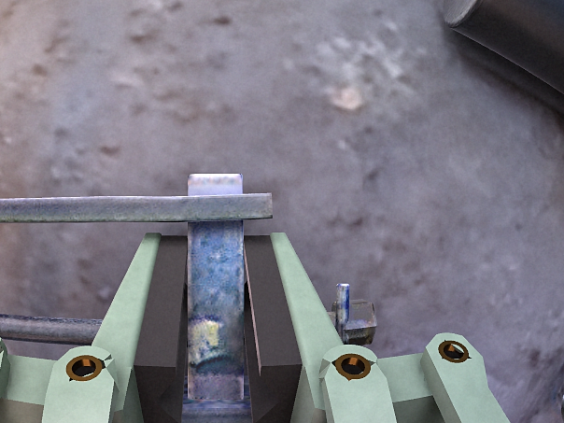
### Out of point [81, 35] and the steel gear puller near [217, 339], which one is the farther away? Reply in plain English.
It would be point [81, 35].

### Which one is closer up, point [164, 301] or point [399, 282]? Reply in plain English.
Point [164, 301].

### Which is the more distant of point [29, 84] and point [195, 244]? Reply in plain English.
I think point [29, 84].

